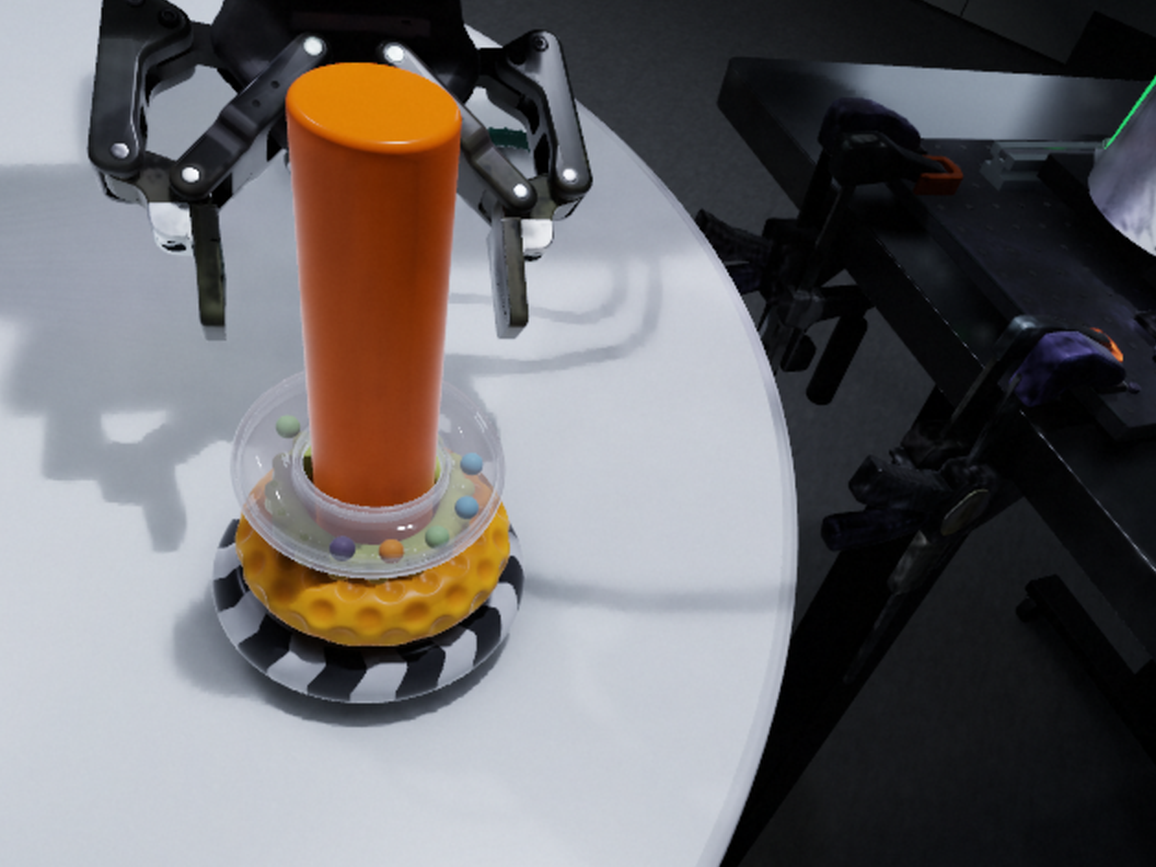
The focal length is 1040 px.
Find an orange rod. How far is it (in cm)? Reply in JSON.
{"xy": [352, 254], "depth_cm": 25.4}
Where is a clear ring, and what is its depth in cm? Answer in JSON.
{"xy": [271, 473], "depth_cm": 30.6}
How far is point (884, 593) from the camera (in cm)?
92.2
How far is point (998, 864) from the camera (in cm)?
161.8
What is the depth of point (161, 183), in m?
0.314
